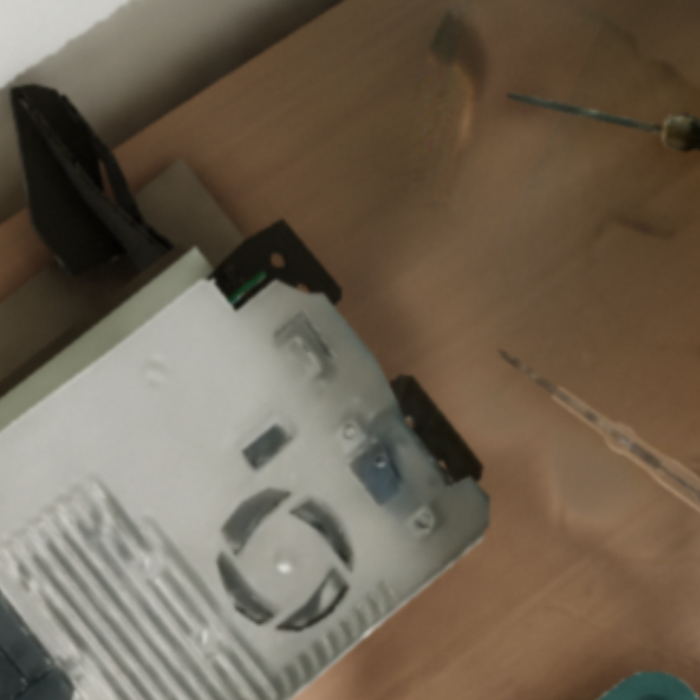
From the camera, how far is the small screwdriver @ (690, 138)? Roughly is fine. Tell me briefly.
It's roughly 1.21 metres from the lens.
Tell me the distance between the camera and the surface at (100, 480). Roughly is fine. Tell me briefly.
Its depth is about 0.94 metres.
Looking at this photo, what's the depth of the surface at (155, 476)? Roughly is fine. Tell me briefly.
The depth is 0.94 metres.
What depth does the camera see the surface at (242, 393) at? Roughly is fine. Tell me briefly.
Roughly 0.95 metres.
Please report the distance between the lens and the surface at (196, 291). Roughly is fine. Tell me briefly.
0.96 metres or so.
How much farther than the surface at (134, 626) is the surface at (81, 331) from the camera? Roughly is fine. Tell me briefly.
My estimate is 0.18 metres.
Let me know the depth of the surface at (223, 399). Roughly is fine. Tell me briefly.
0.95 metres.
